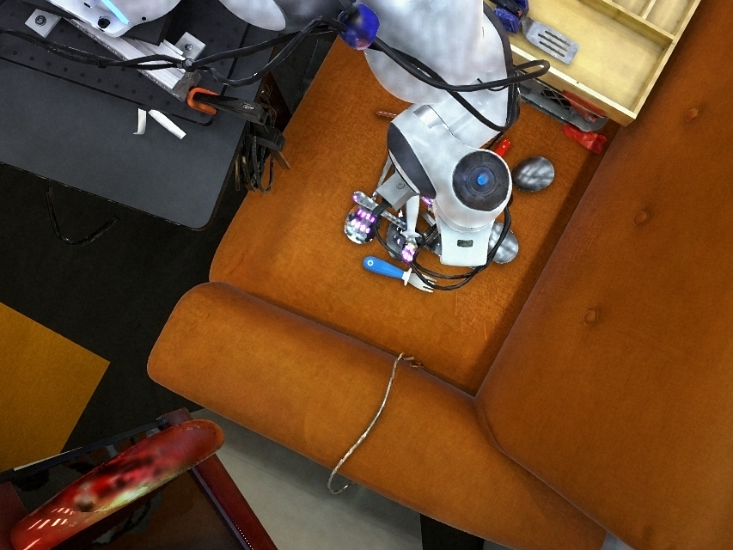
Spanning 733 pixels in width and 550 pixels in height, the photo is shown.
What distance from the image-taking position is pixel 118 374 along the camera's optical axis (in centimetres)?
163.8

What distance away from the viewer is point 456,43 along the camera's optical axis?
0.540 metres

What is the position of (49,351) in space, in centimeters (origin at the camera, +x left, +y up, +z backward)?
(78.1, -18.9, -165.4)

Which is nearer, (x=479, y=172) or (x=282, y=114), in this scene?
(x=479, y=172)

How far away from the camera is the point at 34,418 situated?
1638 mm

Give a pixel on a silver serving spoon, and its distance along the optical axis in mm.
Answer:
[537, 180], 1199 mm

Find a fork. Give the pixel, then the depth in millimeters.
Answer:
(393,271), 1175 millimeters

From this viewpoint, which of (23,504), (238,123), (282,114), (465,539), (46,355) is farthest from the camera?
(46,355)

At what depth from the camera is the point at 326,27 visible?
0.489 m

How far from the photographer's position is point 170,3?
2.830 ft

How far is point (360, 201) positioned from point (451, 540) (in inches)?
34.20

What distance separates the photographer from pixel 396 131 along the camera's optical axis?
2.662 feet

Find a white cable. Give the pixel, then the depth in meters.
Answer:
(334,471), 1.012 meters

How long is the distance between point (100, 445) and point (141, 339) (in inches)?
52.24

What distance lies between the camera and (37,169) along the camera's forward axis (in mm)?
925

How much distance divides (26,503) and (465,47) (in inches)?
17.89

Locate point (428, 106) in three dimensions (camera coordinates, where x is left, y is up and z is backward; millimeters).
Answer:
(-76, 207, -807)

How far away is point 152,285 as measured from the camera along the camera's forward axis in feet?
5.438

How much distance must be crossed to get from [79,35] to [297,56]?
83.3cm

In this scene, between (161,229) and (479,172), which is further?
(161,229)
